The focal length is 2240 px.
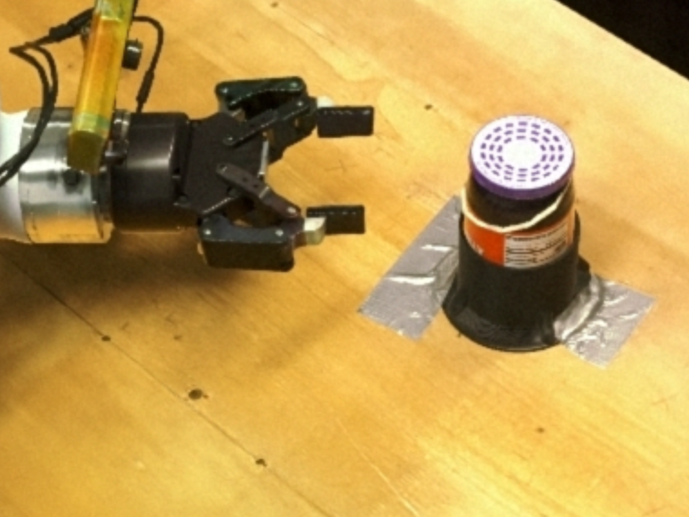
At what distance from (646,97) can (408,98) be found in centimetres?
17.3

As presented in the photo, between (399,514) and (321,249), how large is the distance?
224 mm

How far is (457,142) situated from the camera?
63.09 inches

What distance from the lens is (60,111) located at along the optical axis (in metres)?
1.439

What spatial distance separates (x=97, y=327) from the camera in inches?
59.17

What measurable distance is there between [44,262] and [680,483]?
459 mm

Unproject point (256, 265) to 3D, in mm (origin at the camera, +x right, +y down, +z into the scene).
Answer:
(-55, 4, 1403)

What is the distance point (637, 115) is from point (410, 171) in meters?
0.172

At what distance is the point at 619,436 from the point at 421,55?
37.0cm

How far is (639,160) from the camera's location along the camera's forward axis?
5.201 feet

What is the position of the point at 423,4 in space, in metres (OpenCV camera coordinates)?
(0.060, -0.193, 1.697)

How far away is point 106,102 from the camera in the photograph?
135.9cm

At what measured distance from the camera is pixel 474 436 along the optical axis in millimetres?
1435

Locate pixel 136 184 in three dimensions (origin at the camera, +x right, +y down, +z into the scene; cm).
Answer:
(-13.1, -4.7, 141.3)

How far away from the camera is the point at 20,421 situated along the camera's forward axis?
1.454 meters

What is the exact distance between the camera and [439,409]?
1.450m

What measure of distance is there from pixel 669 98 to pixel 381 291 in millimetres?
275

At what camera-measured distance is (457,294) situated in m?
1.487
